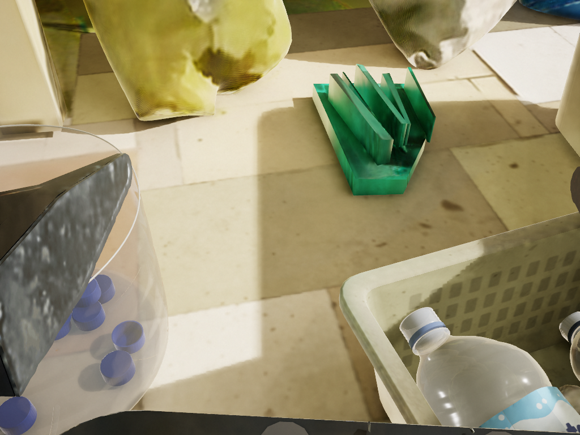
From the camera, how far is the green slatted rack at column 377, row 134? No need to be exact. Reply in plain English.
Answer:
I'd estimate 67 cm.
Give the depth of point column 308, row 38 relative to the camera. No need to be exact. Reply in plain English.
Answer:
Point column 308, row 38 sits about 100 cm away.
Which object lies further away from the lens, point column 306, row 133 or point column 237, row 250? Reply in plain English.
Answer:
It would be point column 306, row 133.
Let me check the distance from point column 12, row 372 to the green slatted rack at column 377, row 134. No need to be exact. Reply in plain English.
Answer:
Straight line: 63 cm.
